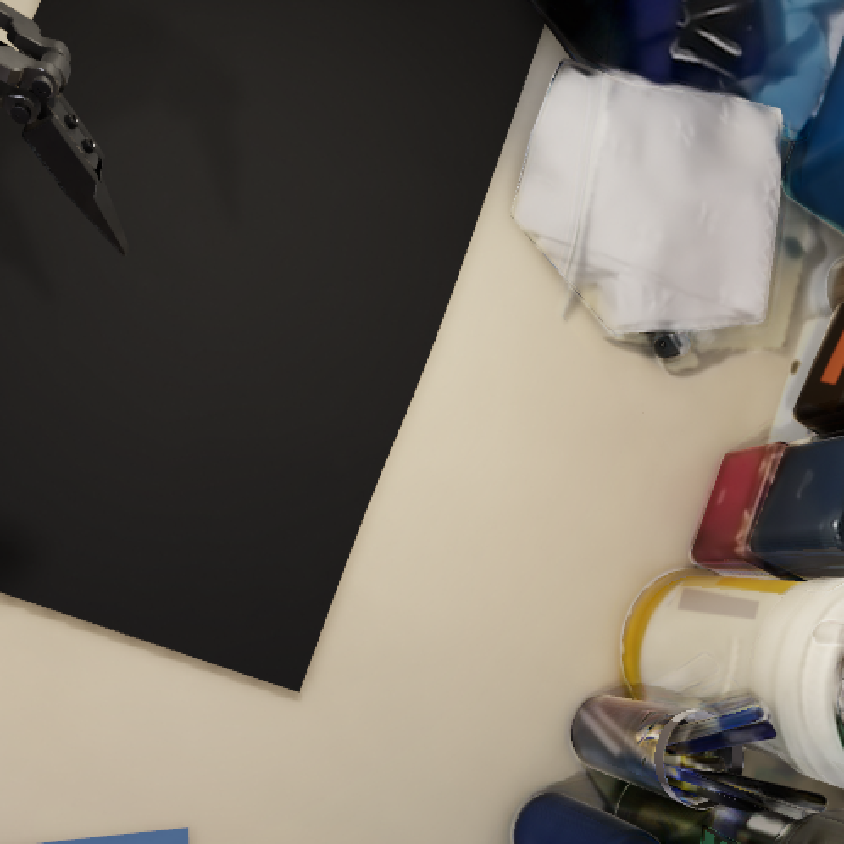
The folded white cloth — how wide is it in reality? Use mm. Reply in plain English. Just about 183 mm.
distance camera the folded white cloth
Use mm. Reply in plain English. Roughly 591 mm.
